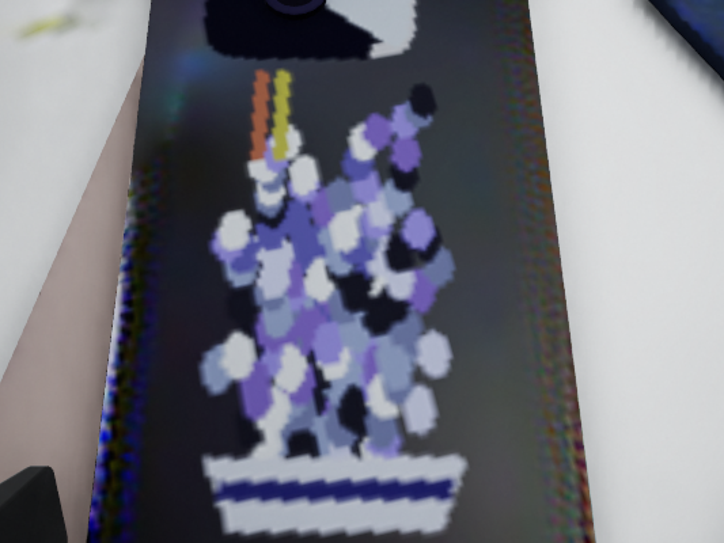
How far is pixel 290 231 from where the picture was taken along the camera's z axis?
5.63 inches

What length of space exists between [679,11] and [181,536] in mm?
153

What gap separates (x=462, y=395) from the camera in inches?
5.17

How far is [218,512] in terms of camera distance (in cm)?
12.3

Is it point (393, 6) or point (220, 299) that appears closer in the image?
point (220, 299)

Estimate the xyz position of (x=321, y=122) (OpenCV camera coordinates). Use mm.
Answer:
(-8, -28, 153)

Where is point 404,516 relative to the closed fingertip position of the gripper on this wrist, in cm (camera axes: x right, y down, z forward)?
(0.1, 0.7, 1.5)

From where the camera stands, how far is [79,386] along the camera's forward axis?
0.140 metres

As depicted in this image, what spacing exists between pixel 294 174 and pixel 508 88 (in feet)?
0.146

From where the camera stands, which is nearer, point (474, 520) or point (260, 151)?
point (474, 520)

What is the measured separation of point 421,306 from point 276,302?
0.080 ft

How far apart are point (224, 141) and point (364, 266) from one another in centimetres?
3.6

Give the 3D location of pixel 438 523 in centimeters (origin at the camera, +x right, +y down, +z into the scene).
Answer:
(1.1, 3.8, 12.3)

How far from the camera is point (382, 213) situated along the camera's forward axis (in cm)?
14.5

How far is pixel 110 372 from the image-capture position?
132 mm

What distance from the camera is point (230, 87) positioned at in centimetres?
15.6

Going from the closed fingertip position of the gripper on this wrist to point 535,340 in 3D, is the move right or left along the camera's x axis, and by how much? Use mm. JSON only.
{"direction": "right", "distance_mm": 24}

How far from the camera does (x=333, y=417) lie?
0.425 feet

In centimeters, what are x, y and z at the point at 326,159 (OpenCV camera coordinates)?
(-0.6, -2.0, 14.9)

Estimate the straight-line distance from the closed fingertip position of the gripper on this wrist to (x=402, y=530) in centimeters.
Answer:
1.7

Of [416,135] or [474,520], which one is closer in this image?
[474,520]

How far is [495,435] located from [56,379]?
2.95 inches

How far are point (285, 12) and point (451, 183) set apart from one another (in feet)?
0.160

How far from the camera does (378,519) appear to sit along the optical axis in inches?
4.85
